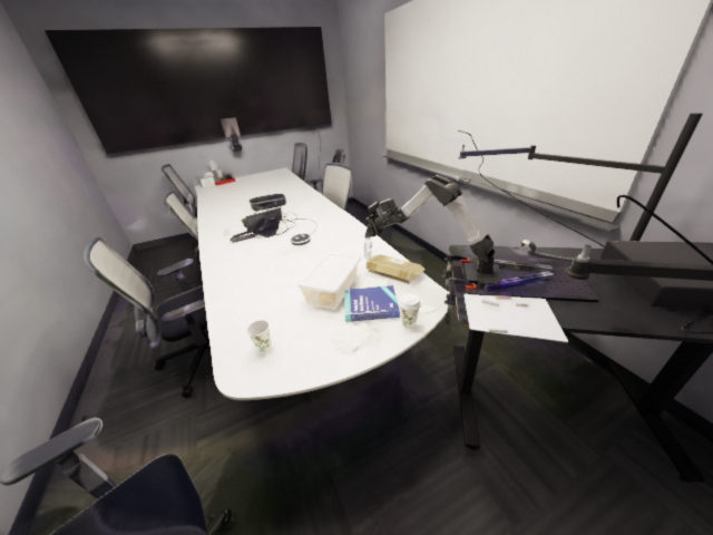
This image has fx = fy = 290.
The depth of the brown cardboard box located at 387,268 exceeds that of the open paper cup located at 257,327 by 0.36m.
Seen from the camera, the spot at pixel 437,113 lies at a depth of 2.46m.
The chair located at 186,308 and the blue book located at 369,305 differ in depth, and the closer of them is the blue book.
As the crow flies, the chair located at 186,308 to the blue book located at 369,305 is 1.06m.
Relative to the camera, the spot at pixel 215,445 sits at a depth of 1.58m.
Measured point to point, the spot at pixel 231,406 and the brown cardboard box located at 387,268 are 1.28m apart.
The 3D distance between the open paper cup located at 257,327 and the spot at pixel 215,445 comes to 0.91m.
